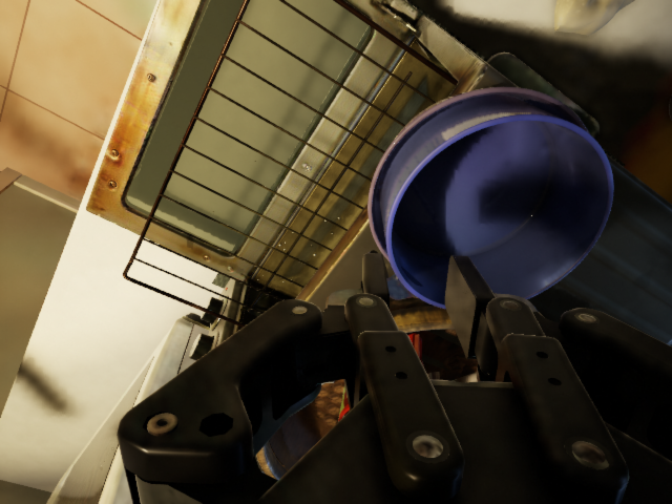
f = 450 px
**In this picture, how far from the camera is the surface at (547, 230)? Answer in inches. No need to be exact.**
10 in

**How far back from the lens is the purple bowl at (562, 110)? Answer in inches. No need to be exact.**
8 in

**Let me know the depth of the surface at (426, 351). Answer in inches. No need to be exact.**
14 in

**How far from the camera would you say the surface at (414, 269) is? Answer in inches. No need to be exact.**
10 in

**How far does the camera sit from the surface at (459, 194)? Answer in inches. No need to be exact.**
10 in

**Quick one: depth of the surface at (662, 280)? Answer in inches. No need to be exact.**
13 in

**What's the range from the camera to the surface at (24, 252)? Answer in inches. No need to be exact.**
52 in

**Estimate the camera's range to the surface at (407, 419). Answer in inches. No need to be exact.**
3 in

